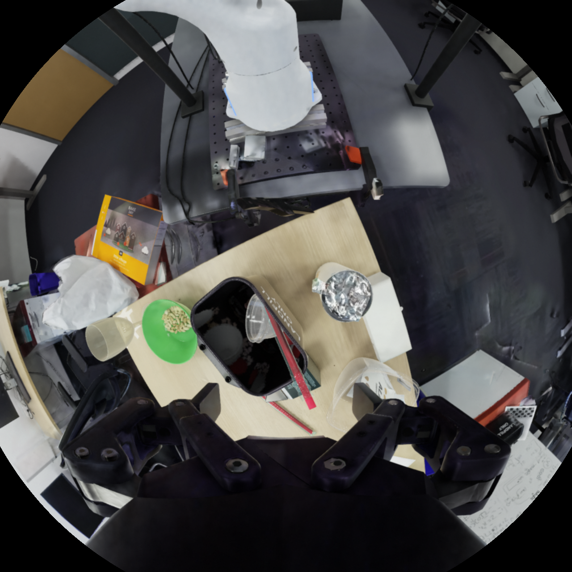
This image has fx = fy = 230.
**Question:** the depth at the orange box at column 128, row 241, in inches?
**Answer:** 25.6 in.

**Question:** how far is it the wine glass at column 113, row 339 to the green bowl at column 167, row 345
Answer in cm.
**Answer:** 17.4 cm.

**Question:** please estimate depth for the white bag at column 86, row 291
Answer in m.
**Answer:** 0.550 m.

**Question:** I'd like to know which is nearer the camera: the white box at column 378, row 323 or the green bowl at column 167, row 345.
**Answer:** The white box.

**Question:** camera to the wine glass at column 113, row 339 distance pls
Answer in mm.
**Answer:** 340 mm.

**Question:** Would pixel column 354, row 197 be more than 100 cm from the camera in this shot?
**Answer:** No.

